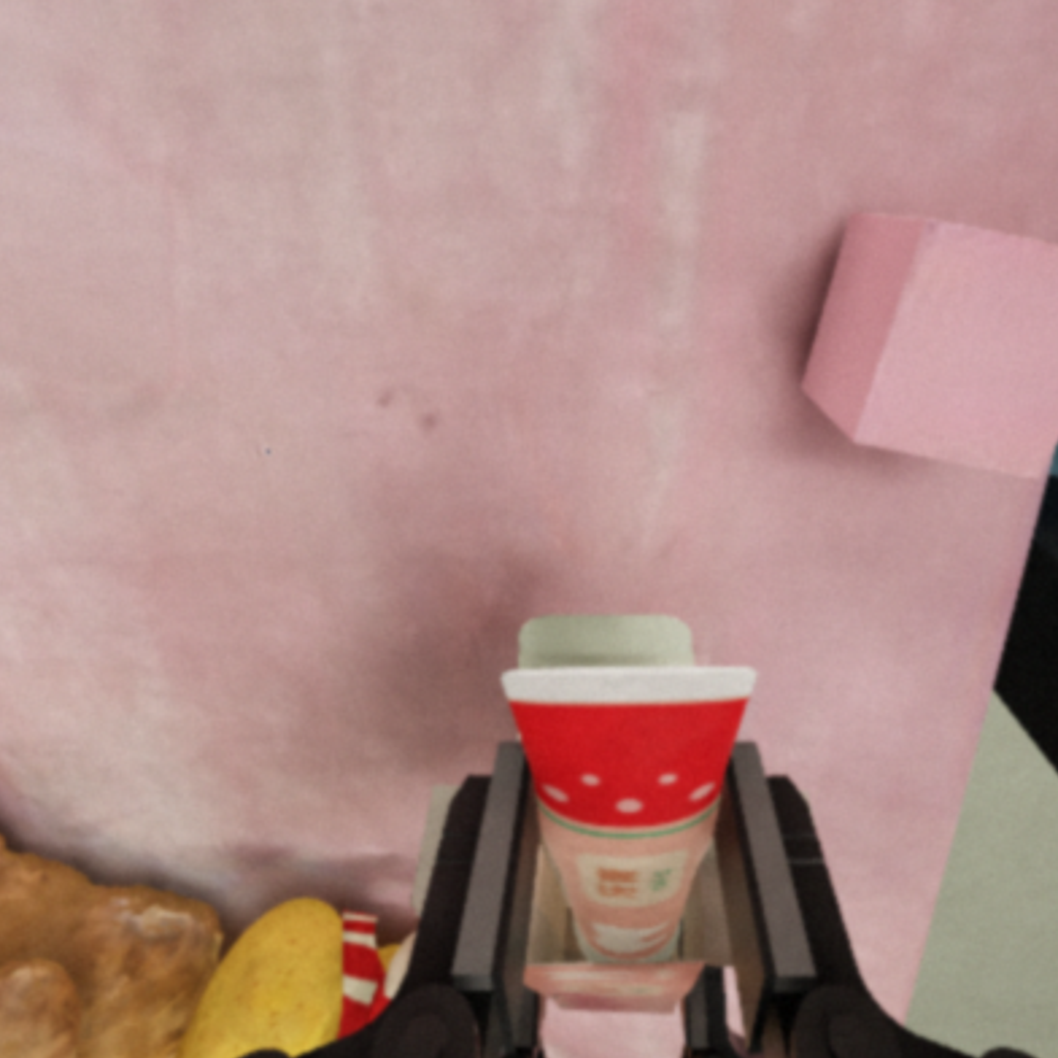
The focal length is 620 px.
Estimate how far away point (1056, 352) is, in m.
0.195
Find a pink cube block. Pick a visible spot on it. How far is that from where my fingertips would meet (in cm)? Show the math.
Where the fingertips would meet: pixel (627, 802), depth ≈ 11.1 cm
Pink cube block: pixel (902, 306), depth ≈ 18.9 cm
Forward = object depth - fingertip depth = 18.9 - 11.1 = 7.8 cm
Right of the fingertips ≈ 8.6 cm
Down from the fingertips ≈ -10.9 cm
Straight-line distance = sqrt(forward^2 + right^2 + down^2) = sqrt(7.8^2 + 8.6^2 + (-10.9)^2) = 15.9 cm
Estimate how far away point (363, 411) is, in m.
0.268
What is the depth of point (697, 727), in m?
0.090
